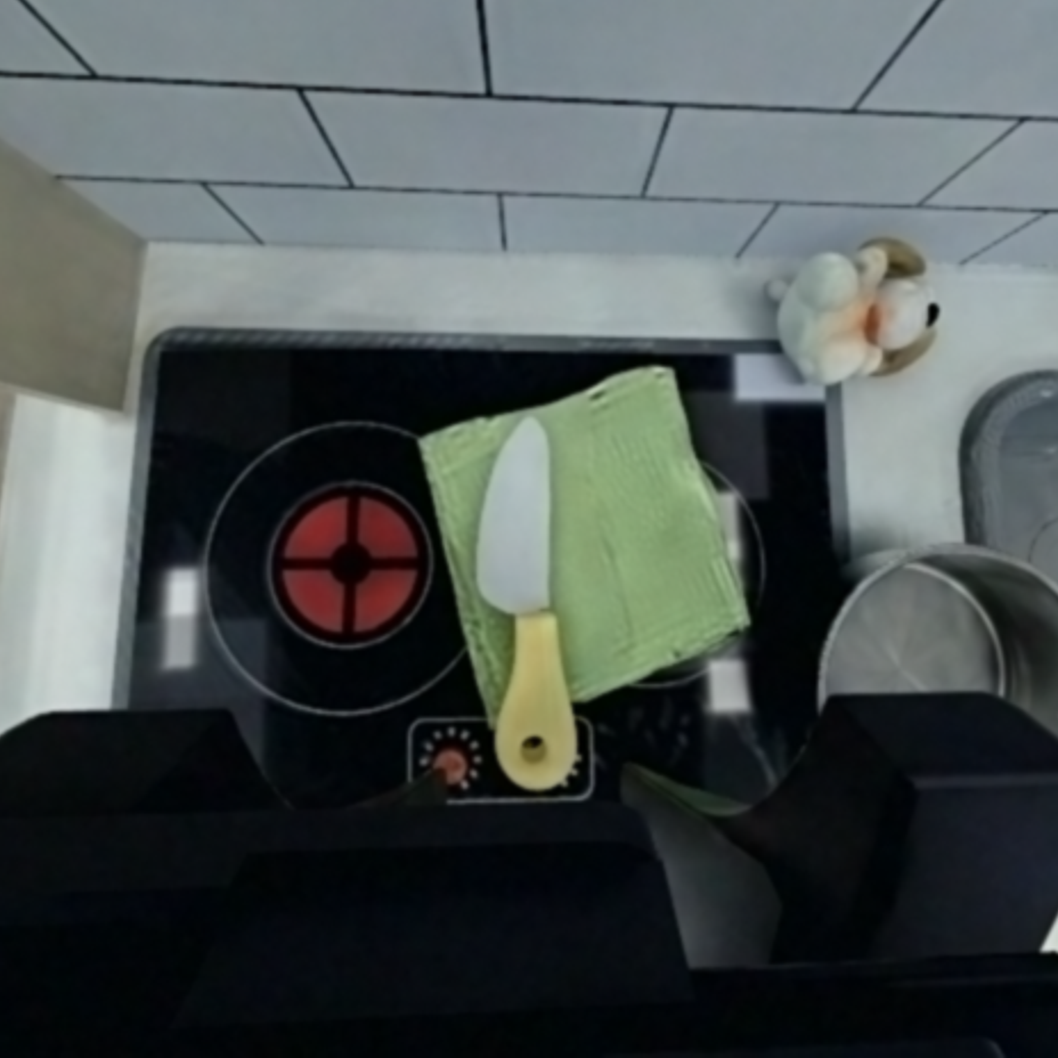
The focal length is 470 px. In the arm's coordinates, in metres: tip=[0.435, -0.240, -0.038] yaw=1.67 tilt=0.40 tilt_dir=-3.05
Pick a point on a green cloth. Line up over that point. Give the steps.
Green cloth: at (639, 548)
Going straight down, the gripper lands at: (534, 727)
Gap right in the image ≈ 0.039 m
Gap up in the image ≈ 0.066 m
Image right, in the arm's axes = (cos(yaw), sin(yaw)) = (cos(1.67), sin(1.67)) = (-0.099, 0.995)
Image up, in the arm's axes = (-sin(yaw), cos(yaw)) = (-0.995, -0.099)
Move = gap right * image right + gap up * image up = 0.039 * (-0.099, 0.995) + 0.066 * (-0.995, -0.099) = (-0.070, 0.032) m
Target = tip + move = (0.435, -0.240) + (-0.070, 0.032) = (0.365, -0.208) m
Length of the move = sqrt((-0.070)^2 + 0.032^2) = 0.077 m
Lined up before moving (within 0.02 m)? 0.077 >= 0.02, so no
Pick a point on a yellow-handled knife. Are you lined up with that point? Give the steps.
Yellow-handled knife: at (511, 486)
Going straight down, the gripper lands at: (534, 727)
Gap right in the image ≈ -0.008 m
Gap up in the image ≈ 0.089 m
Image right, in the arm's axes = (cos(yaw), sin(yaw)) = (cos(1.67), sin(1.67)) = (-0.099, 0.995)
Image up, in the arm's axes = (-sin(yaw), cos(yaw)) = (-0.995, -0.099)
Move = gap right * image right + gap up * image up = -0.008 * (-0.099, 0.995) + 0.089 * (-0.995, -0.099) = (-0.088, -0.017) m
Target = tip + move = (0.435, -0.240) + (-0.088, -0.017) = (0.347, -0.257) m
Length of the move = sqrt((-0.088)^2 + (-0.017)^2) = 0.090 m
Lined up (within 0.02 m)? 0.090 >= 0.02, so no
